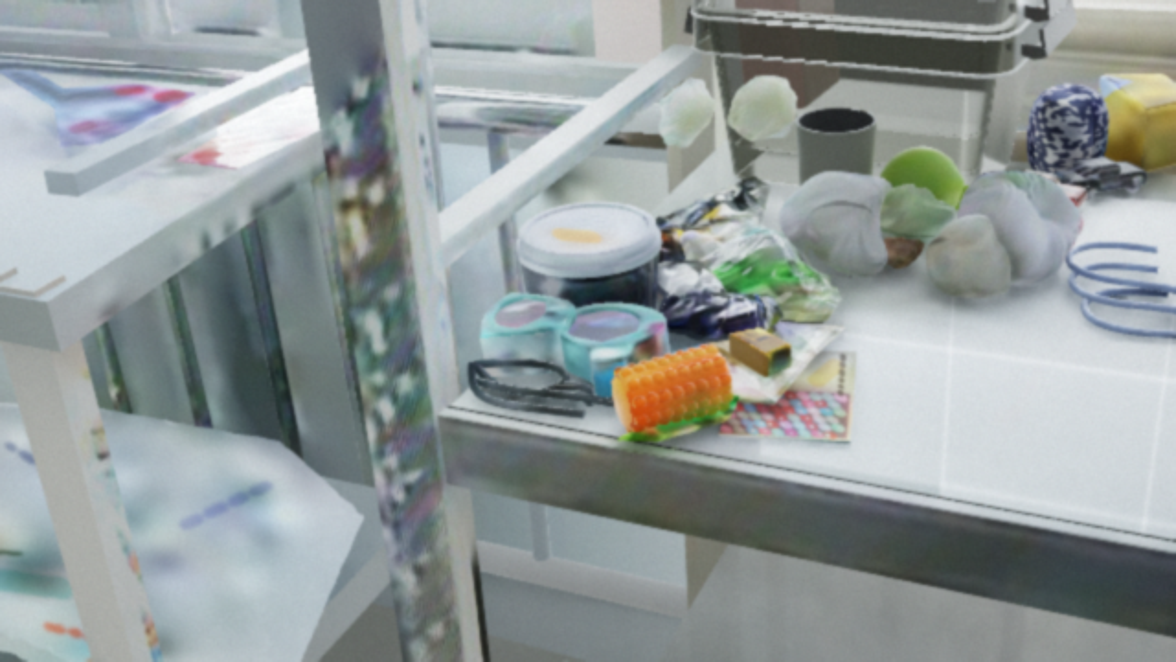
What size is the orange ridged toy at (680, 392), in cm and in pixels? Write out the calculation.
Real span ≈ 6.7 cm
Edge pixels: (615, 410), (731, 379)
Span in the image = √((731 − 615)² + (410 − 379)²) = 120 px
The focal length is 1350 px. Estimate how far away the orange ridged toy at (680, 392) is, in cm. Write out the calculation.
Depth = focal length × real span / span in the image = 1350 × 6.7 / 120 = 75.4 cm
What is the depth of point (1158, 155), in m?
1.045
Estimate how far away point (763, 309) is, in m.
0.848
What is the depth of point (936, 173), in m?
0.947
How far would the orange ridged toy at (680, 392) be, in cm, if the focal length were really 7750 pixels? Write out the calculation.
Depth = focal length × real span / span in the image = 7750 × 6.7 / 120 = 432.7 cm
